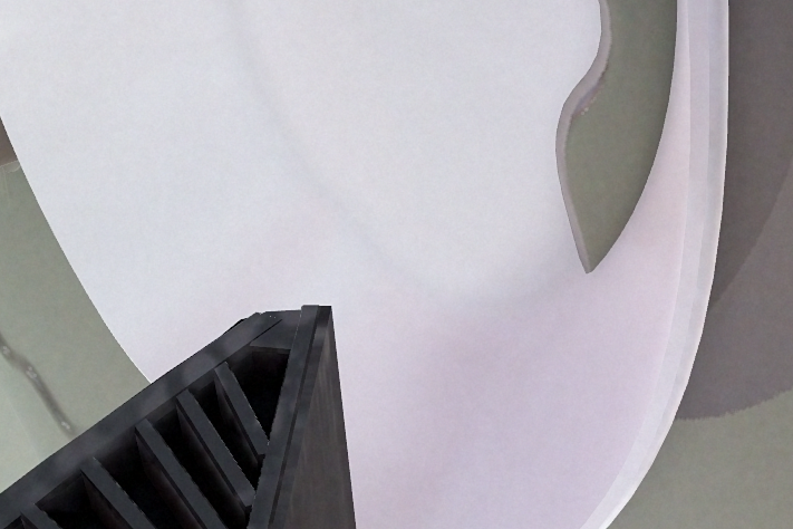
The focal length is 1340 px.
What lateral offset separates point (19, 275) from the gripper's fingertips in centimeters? 15.8 cm to the left
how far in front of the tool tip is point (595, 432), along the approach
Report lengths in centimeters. 5.0 cm
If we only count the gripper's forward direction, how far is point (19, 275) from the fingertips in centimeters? 24.5 cm
